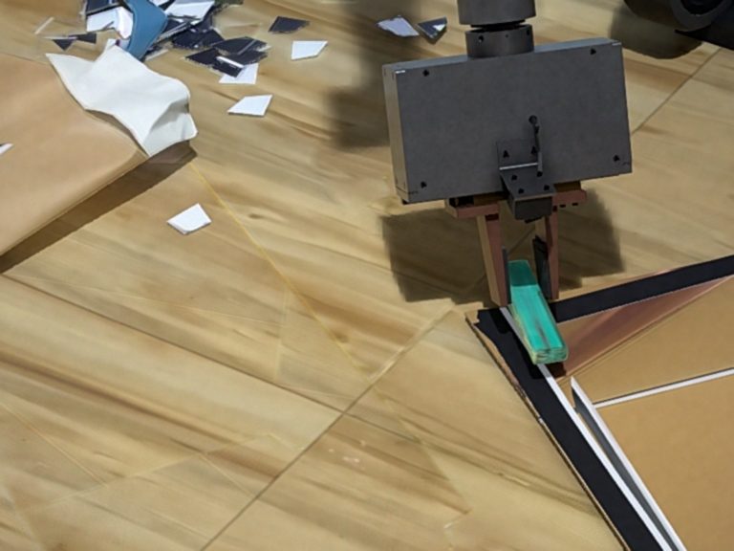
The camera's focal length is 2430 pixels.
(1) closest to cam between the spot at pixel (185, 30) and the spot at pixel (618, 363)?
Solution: the spot at pixel (618, 363)
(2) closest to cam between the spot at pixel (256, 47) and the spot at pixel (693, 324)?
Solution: the spot at pixel (693, 324)
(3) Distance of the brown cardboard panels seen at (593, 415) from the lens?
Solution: 4.9 ft
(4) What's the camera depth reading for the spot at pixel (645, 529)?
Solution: 4.6 ft
